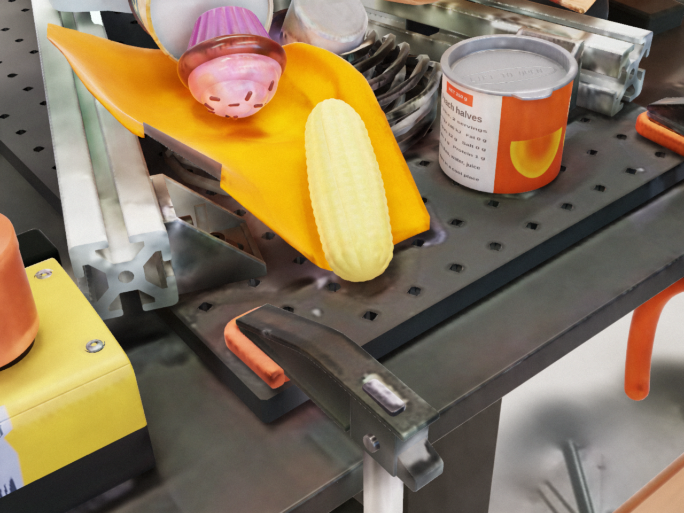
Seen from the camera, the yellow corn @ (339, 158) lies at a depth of 39.1 cm.
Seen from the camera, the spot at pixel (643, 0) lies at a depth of 64.0 cm.
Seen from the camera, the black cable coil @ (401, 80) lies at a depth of 49.5 cm.
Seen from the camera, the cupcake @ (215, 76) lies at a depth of 40.7 cm.
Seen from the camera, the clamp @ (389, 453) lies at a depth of 29.9 cm.
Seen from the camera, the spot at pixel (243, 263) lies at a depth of 39.3 cm.
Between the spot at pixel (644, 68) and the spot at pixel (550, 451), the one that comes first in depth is the spot at pixel (644, 68).
